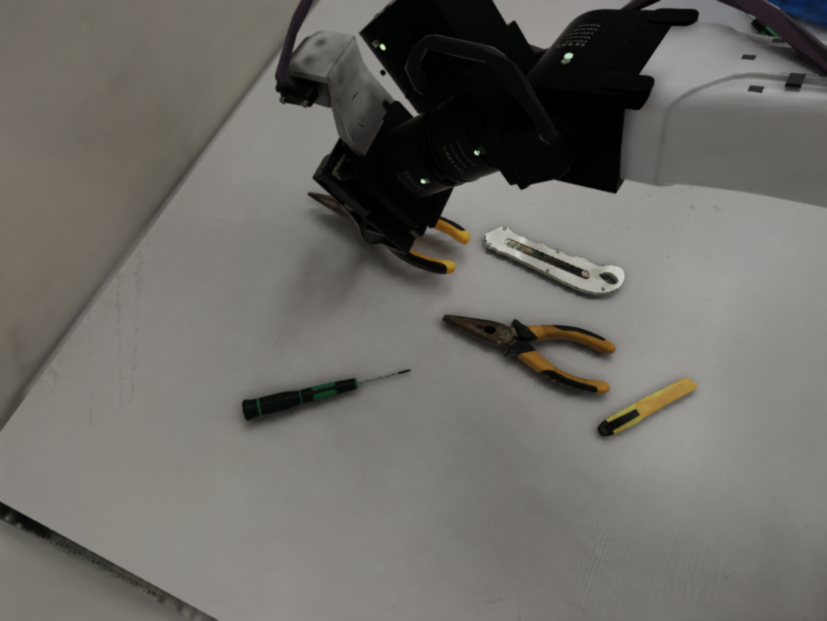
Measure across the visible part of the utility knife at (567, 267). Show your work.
Actual size ≈ 14.0 cm
Edges: (484, 238), (619, 286)
Size in pixels = √((619 − 484)² + (286 − 238)²) = 143 px
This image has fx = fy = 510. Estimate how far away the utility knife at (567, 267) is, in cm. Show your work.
Distance = focal length × actual size ÷ size in pixels = 510 × 14.0 ÷ 143 = 49.9 cm
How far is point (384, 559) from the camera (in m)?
0.406
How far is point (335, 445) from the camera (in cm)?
43.5
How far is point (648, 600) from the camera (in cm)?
40.7
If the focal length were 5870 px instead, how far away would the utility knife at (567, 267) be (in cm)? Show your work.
Distance = focal length × actual size ÷ size in pixels = 5870 × 14.0 ÷ 143 = 574.7 cm
